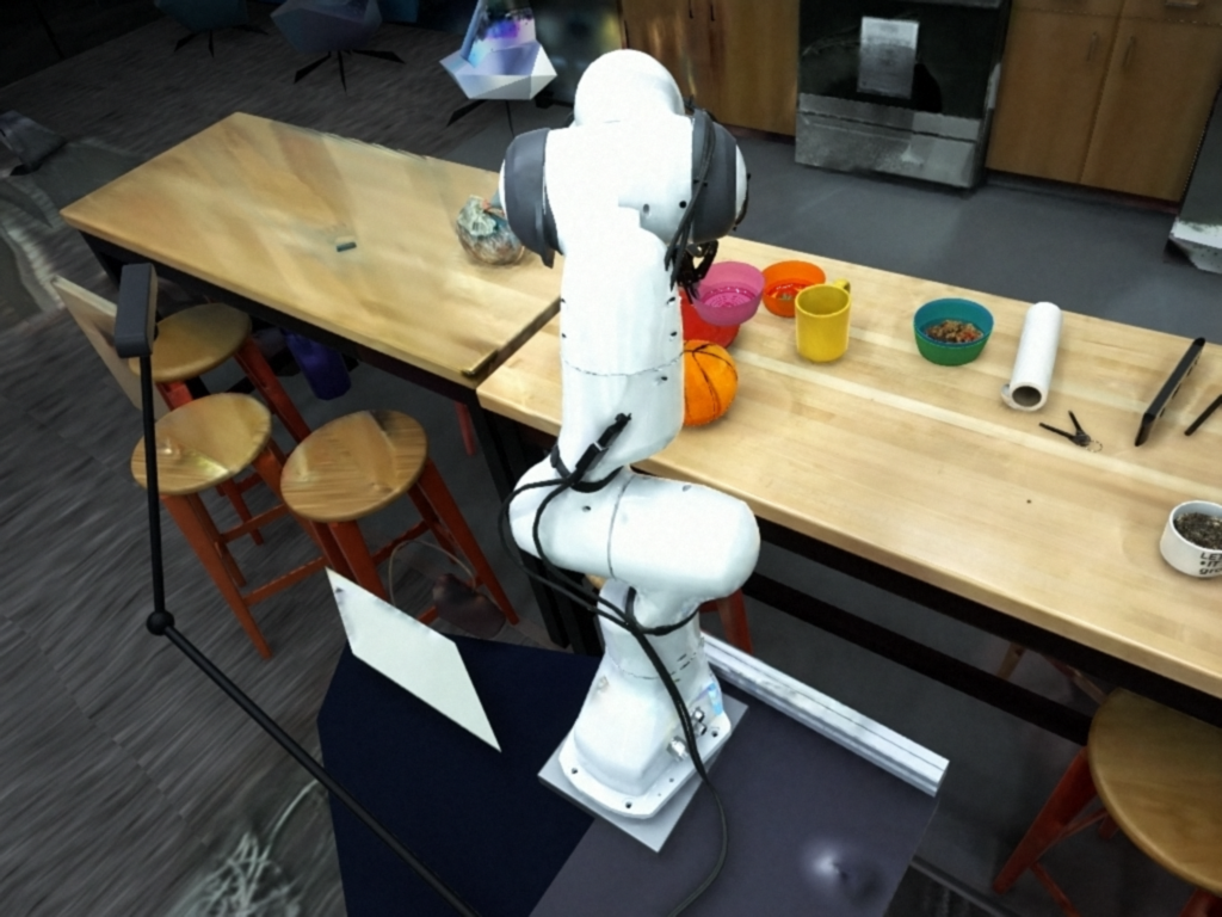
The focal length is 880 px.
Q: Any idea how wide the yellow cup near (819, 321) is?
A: The real width of the yellow cup near (819, 321) is roughly 0.3ft.
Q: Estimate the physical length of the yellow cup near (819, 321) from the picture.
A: The length of the yellow cup near (819, 321) is about 0.4ft.
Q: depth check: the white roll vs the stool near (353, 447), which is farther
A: Seen from the camera, of the white roll and the stool near (353, 447) the further one is the stool.
